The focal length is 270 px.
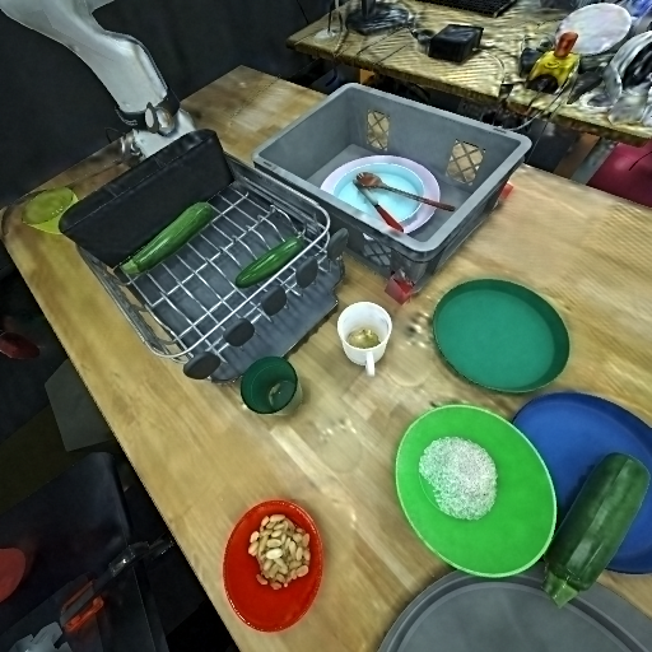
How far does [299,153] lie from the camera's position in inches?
22.92

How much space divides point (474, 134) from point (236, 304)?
51.1cm

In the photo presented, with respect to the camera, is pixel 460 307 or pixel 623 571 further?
pixel 460 307

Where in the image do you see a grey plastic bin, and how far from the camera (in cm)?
(304, 170), 61.7 cm

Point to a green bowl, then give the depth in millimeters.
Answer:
(525, 539), 278 millimeters

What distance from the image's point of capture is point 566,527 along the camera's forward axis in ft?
0.925

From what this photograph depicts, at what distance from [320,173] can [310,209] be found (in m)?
0.248

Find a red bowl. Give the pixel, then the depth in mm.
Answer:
(292, 605), 295 mm

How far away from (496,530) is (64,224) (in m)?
0.738

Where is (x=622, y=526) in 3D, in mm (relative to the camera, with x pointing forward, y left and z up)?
(273, -296, -200)

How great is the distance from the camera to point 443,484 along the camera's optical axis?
1.129 feet

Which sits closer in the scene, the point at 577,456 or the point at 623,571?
the point at 623,571

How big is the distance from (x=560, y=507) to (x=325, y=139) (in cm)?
74.6

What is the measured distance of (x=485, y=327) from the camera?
0.429 meters

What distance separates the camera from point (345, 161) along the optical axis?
65.1cm

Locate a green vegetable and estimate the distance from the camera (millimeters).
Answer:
(583, 564), 256 millimeters

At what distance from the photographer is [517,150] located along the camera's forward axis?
0.428m

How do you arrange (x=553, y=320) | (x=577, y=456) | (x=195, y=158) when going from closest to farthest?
(x=577, y=456) → (x=553, y=320) → (x=195, y=158)

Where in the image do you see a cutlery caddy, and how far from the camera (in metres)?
[158,205], 0.498 metres

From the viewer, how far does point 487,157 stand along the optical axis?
0.487 meters

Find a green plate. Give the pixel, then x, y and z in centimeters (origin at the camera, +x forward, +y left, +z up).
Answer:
[490,336], at (42.2, -25.4, -1.7)

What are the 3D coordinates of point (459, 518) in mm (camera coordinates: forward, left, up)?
(327, -159, -230)

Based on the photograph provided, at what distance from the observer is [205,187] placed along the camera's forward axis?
0.540m
